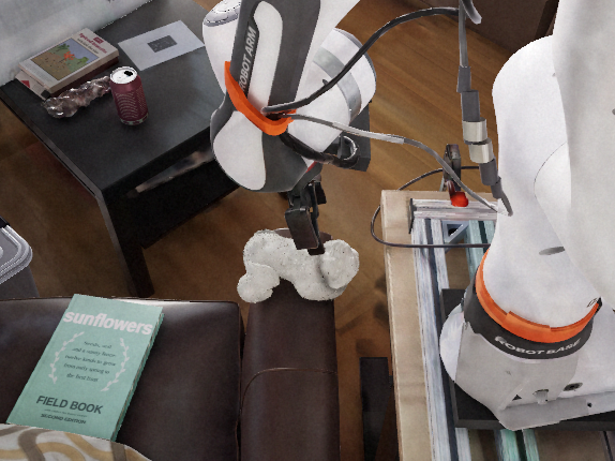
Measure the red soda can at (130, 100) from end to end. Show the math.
Physical span ≈ 12.8 cm
Opposite edges: (121, 67), (137, 124)
Span in the image = √((137 - 121)² + (124 - 67)²) = 59 px
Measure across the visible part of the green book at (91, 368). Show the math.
Physical span ≈ 16.2 cm
Opposite edges: (45, 350), (135, 385)
Span in the image = √((135 - 45)² + (385 - 350)²) = 97 px
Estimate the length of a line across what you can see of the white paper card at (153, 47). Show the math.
Physical span ≈ 17.7 cm
Opposite edges: (128, 57), (192, 33)
Span in the image = √((192 - 128)² + (57 - 33)²) = 68 px
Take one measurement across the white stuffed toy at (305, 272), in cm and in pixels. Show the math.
Physical span ≈ 15.5 cm
Opposite edges: (244, 264), (351, 279)
Span in the image = √((351 - 244)² + (279 - 264)²) = 108 px
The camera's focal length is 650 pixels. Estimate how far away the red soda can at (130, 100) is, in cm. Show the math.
Depth = focal length · physical span / span in the image = 650 · 12.8 / 59 = 141.0 cm
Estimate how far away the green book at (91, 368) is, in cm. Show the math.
Depth = focal length · physical span / span in the image = 650 · 16.2 / 97 = 108.6 cm
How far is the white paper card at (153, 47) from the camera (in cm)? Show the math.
Depth = focal length · physical span / span in the image = 650 · 17.7 / 68 = 169.2 cm
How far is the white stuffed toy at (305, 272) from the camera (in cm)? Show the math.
Depth = focal length · physical span / span in the image = 650 · 15.5 / 108 = 93.3 cm
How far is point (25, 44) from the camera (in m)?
1.541
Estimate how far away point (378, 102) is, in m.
2.229
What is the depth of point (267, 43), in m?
0.480
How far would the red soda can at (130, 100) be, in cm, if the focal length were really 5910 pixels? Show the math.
Depth = focal length · physical span / span in the image = 5910 · 12.8 / 59 = 1282.2 cm
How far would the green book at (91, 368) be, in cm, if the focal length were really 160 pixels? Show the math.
Depth = focal length · physical span / span in the image = 160 · 16.2 / 97 = 26.7 cm
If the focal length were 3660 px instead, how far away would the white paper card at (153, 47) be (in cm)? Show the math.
Depth = focal length · physical span / span in the image = 3660 · 17.7 / 68 = 952.7 cm
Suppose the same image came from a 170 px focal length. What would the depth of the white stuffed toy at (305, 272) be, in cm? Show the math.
Depth = focal length · physical span / span in the image = 170 · 15.5 / 108 = 24.4 cm
